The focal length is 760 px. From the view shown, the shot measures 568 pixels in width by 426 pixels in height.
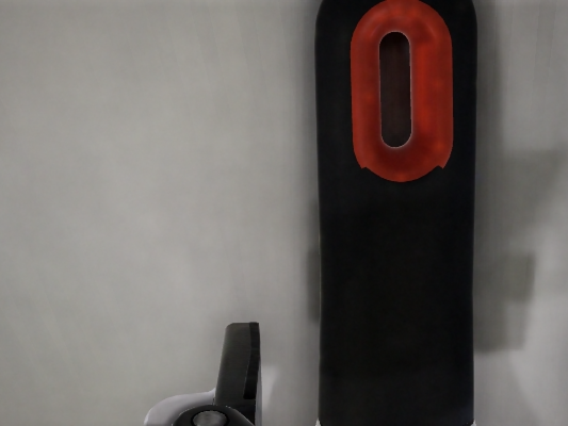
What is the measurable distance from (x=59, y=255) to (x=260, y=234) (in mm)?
50

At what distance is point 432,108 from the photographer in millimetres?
160

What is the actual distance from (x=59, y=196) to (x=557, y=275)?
4.90 inches

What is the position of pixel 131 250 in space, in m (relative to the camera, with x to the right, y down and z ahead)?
(-0.038, 0.009, 0.186)

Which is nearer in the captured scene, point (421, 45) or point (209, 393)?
point (209, 393)

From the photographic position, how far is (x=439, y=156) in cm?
16.0

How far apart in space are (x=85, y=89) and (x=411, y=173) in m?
0.077

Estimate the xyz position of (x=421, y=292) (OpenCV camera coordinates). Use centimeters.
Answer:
(2.9, 1.7, 16.3)

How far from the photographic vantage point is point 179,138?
0.588 ft

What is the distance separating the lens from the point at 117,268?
188 millimetres

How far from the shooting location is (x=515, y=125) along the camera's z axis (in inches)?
7.09

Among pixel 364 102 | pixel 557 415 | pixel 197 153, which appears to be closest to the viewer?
pixel 364 102

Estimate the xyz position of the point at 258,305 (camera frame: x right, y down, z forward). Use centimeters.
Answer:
(-0.6, 2.3, 19.1)

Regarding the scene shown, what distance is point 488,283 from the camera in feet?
0.627

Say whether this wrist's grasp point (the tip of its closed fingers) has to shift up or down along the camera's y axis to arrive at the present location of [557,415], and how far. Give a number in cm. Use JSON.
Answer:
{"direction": "down", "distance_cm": 2.4}

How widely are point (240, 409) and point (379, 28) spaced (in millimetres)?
82

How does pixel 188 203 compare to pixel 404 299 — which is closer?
pixel 404 299

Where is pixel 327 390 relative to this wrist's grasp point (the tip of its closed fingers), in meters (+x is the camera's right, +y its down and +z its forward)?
(-0.018, 0.011, 0.001)

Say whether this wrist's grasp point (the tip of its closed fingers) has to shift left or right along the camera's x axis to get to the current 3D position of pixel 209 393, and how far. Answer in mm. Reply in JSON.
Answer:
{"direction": "left", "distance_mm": 41}

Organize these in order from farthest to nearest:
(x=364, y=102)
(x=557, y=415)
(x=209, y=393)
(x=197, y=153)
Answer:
(x=557, y=415), (x=197, y=153), (x=364, y=102), (x=209, y=393)

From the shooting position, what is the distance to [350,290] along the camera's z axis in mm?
164

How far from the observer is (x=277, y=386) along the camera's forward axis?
0.648 ft

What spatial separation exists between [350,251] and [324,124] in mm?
28

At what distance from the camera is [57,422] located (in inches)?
7.83

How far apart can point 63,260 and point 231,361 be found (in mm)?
66

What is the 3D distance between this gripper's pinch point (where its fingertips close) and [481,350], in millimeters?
35
